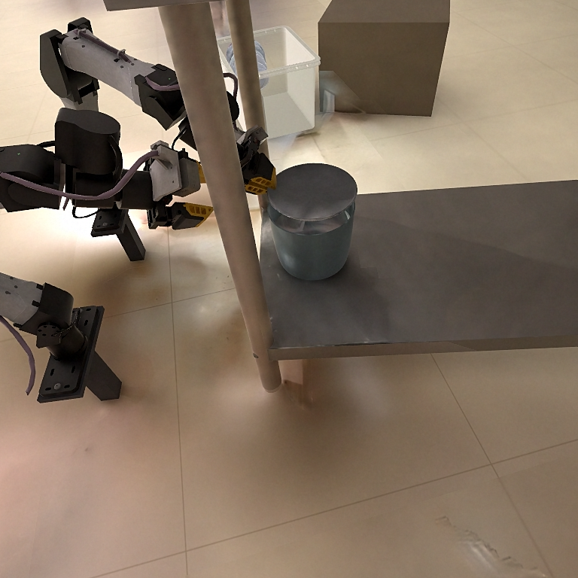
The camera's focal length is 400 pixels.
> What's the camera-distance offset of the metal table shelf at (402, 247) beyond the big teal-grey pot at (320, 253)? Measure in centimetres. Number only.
12.1
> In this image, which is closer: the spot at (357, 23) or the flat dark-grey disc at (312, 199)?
flat dark-grey disc at (312, 199)
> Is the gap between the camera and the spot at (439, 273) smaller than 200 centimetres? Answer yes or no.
Yes.
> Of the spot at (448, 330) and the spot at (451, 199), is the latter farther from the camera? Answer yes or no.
Yes.
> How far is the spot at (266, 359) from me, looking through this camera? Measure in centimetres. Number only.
79.6
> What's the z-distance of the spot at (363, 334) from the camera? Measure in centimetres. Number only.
77.6
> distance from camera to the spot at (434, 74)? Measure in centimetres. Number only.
153.8
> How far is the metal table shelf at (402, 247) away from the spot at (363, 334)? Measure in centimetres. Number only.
26.1
